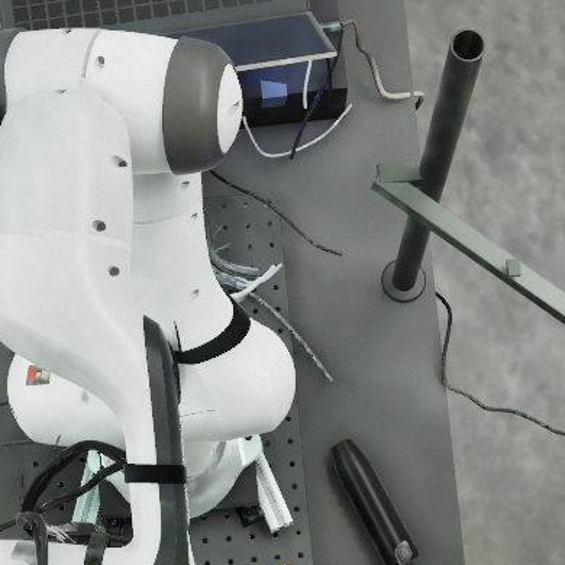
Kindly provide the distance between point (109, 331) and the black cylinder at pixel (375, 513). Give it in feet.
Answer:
approx. 2.5 ft
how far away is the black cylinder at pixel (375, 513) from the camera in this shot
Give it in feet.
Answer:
approx. 6.4 ft
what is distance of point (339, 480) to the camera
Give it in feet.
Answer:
approx. 6.5 ft
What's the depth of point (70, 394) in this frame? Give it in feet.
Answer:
approx. 5.2 ft
